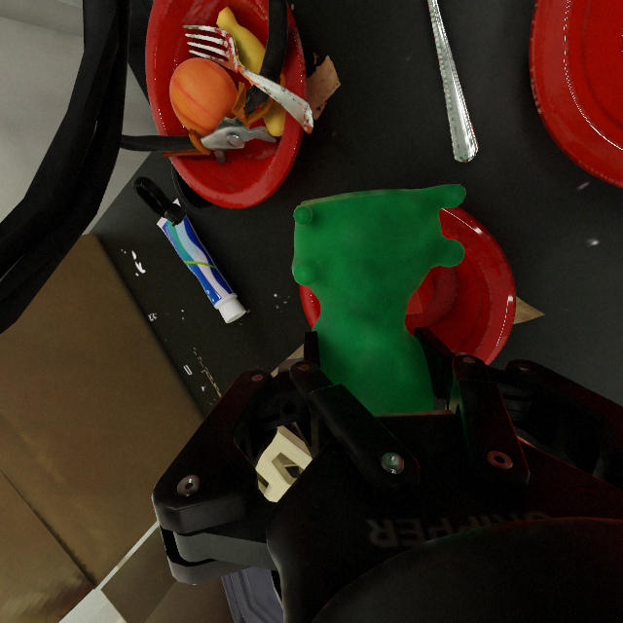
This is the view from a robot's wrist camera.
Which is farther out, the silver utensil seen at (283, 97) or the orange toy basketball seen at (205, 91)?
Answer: The orange toy basketball sits farther back.
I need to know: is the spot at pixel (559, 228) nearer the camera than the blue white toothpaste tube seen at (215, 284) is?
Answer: yes
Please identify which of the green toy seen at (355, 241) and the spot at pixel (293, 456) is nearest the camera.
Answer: Looks like the green toy seen at (355, 241).
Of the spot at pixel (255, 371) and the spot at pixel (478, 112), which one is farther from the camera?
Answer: I think the spot at pixel (478, 112).
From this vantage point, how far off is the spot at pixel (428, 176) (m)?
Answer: About 0.239 meters from the camera.
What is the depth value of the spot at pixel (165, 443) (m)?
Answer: Looks like 0.573 meters.
